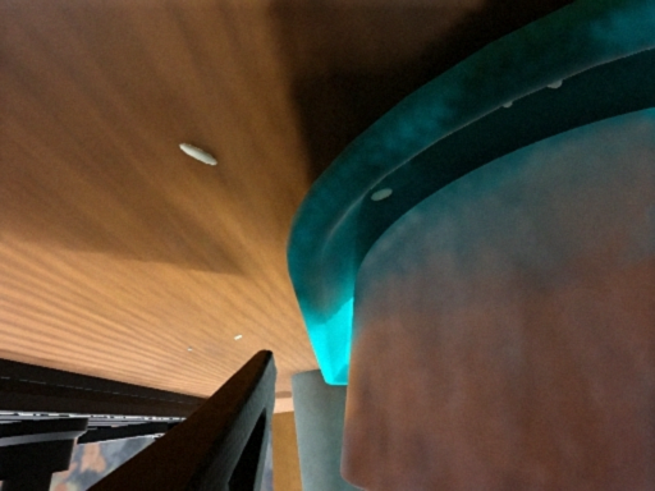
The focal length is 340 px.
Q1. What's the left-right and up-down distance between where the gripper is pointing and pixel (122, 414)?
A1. 15.4 centimeters to the left, then 14.6 centimeters down

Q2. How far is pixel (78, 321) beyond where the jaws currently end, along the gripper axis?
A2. roughly 3.3 centimeters

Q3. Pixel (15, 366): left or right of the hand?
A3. left

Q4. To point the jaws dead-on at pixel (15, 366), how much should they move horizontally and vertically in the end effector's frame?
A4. 15.8 centimeters to the left, then 5.4 centimeters down

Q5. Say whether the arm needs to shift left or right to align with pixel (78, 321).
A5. left

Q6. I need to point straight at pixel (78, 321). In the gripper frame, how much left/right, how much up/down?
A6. 10.0 centimeters to the left, then 1.0 centimeters down

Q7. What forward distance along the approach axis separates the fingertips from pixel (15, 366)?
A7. roughly 5.3 centimeters

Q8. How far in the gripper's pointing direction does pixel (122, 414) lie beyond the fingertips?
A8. roughly 9.8 centimeters

